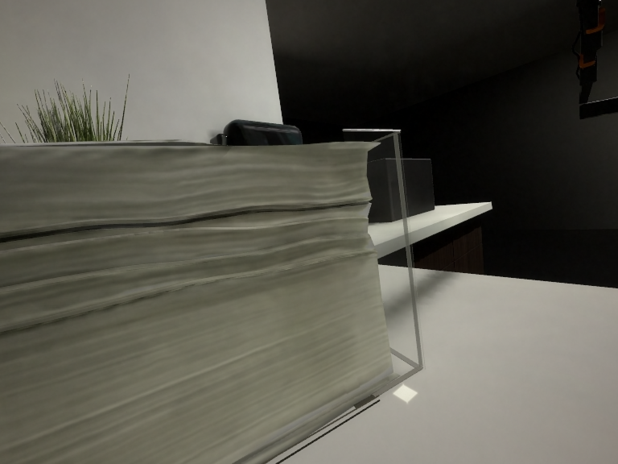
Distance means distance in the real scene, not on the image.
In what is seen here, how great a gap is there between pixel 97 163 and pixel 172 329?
8.1 cm

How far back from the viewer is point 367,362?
0.19 meters

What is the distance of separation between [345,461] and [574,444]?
11.6 centimetres

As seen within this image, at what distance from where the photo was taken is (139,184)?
0.12 m

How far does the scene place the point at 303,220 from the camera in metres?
0.17

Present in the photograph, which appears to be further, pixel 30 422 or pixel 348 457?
pixel 348 457

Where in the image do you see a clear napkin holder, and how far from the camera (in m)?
[397, 295], 0.185 m

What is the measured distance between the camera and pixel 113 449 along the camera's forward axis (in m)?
0.12

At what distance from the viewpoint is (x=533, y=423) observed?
0.14 m

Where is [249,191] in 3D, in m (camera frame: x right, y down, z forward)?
(-0.032, -0.023, 0.148)

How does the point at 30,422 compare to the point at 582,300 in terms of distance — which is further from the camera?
the point at 582,300

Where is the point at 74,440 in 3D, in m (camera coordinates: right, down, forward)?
(-0.099, 0.087, 0.119)

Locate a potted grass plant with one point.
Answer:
[84,133]

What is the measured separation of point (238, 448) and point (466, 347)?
18.6 cm

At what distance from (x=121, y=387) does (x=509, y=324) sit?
29.7 cm

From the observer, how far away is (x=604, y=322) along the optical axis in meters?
0.22

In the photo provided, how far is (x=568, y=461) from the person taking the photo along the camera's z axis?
4.87 inches

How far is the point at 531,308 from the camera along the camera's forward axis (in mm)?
267

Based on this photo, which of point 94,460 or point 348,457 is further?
point 348,457
